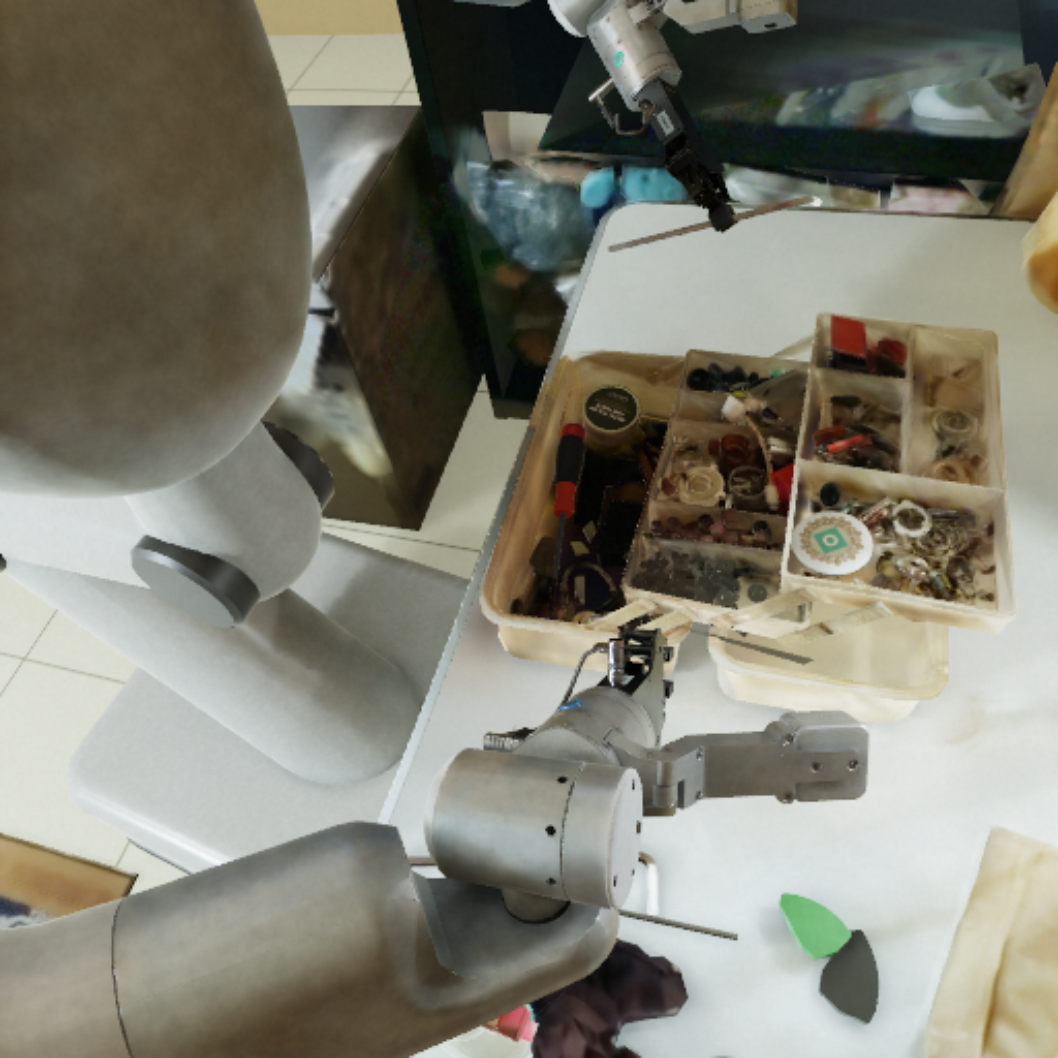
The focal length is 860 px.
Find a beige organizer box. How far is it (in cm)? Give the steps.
Position in the image: (877, 672)
Edge pixels: (519, 477), (1010, 535)
Size in pixels = √((1010 − 519)² + (535 − 477)²) = 494 px
Actual size ≈ 43.3 cm
Distance = focal length × actual size ÷ size in pixels = 860 × 43.3 ÷ 494 = 75.4 cm
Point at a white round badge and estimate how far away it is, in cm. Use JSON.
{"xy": [813, 540], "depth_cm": 66.3}
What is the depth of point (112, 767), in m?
1.091
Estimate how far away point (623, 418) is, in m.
0.919
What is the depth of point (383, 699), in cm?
104.4
